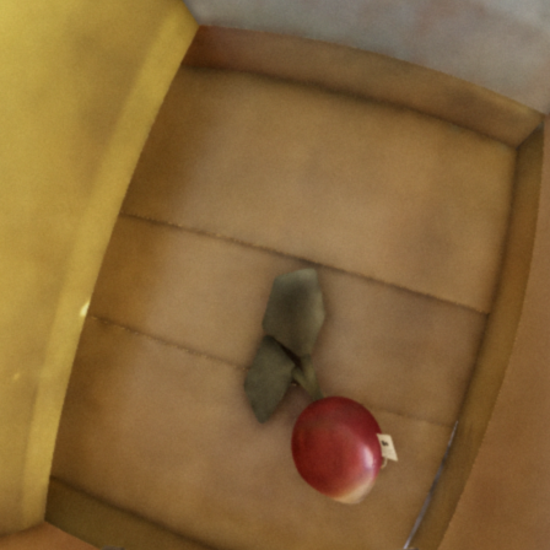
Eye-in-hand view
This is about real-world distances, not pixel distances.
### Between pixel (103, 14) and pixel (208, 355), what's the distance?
It comes to 28.3 cm.

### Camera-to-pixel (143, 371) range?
About 33.4 cm.

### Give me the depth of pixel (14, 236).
19.1 cm, roughly.

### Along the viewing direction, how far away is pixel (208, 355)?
It's 33.4 cm away.

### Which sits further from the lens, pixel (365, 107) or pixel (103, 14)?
Farther: pixel (365, 107)

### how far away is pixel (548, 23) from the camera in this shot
It's about 17.4 cm away.

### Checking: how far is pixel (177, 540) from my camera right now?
Roughly 29.4 cm from the viewpoint.

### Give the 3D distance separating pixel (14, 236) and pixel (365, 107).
Estimated: 31.8 cm.

